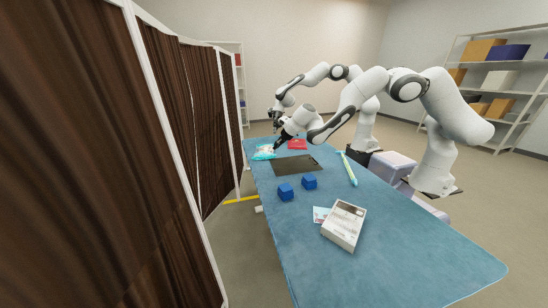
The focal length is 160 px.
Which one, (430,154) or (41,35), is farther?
(430,154)

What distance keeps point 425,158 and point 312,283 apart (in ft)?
2.618

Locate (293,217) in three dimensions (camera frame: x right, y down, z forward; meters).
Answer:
(0.085, 0.275, 0.715)

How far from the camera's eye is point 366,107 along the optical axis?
1.071 meters

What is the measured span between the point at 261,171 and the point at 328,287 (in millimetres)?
667

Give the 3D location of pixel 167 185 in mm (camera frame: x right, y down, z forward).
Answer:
(-314, 94, 486)

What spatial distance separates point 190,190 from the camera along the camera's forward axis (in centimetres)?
62.5

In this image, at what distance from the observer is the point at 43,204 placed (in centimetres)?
20.8

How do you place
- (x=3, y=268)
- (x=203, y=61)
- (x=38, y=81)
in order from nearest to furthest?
(x=3, y=268)
(x=38, y=81)
(x=203, y=61)

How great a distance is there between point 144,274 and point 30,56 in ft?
1.438

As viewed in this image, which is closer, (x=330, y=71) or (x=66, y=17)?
(x=66, y=17)

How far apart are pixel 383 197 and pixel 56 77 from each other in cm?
107.1

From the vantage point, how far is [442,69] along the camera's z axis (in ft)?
2.000

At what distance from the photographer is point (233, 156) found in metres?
1.586

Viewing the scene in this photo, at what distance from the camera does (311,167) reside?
41.92 inches

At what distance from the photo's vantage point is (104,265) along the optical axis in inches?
11.26

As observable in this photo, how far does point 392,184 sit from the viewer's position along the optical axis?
3.511 feet

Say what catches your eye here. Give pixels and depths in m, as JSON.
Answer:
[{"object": "toy hand pump", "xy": [348, 168], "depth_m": 1.011}, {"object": "red certificate folder", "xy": [297, 145], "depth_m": 1.360}, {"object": "black clipboard", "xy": [312, 164], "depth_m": 1.100}, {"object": "white cardboard box", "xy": [347, 220], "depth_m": 0.641}]
